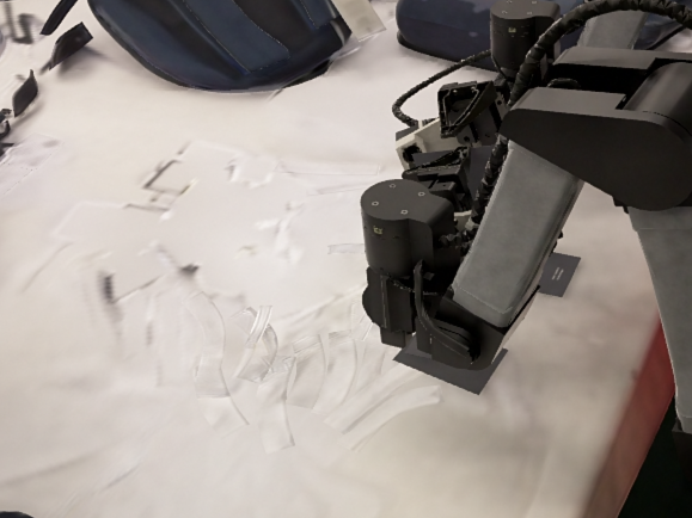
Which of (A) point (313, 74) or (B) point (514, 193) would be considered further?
(A) point (313, 74)

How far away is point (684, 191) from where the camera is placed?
0.592 metres

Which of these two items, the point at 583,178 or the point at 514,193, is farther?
the point at 514,193

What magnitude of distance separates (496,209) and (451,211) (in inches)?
3.11

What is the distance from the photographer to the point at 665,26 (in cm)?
147.4

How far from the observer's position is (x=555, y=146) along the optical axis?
0.625m

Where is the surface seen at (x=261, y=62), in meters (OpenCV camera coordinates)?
(-0.130, -0.301, 1.537)

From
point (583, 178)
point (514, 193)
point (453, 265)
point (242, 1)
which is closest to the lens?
point (583, 178)

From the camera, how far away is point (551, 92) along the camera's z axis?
631 mm

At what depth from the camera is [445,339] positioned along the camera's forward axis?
78.4 centimetres

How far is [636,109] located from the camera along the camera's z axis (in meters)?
0.596

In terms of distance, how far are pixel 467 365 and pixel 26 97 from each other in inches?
42.06

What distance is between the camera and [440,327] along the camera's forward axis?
0.793 m

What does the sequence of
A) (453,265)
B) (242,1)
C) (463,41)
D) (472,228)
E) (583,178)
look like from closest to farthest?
(583,178)
(472,228)
(453,265)
(463,41)
(242,1)

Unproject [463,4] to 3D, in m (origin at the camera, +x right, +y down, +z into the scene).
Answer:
(0.173, -0.376, 1.479)

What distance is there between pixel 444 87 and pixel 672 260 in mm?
446

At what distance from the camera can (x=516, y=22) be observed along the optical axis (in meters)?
1.050

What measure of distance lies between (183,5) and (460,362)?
1.012 meters

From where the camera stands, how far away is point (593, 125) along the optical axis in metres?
0.601

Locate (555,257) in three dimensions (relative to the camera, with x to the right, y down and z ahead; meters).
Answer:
(0.239, -0.002, 1.143)

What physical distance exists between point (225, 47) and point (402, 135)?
1.733 ft

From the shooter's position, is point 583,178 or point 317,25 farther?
point 317,25

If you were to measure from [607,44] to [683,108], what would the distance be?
470 millimetres
